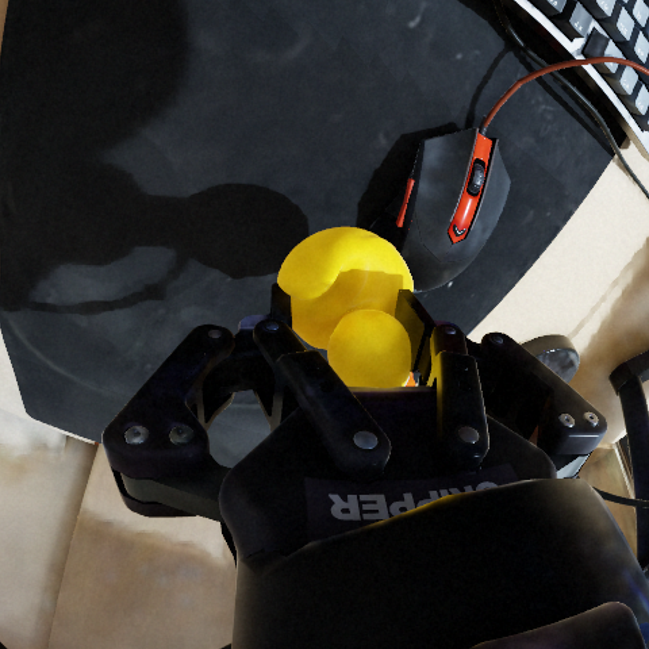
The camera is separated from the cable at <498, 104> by 166 mm.
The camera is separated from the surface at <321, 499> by 69 mm.
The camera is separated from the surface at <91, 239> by 220 mm.
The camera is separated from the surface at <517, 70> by 163 mm.
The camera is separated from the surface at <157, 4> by 122 mm.
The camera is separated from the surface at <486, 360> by 128 mm.
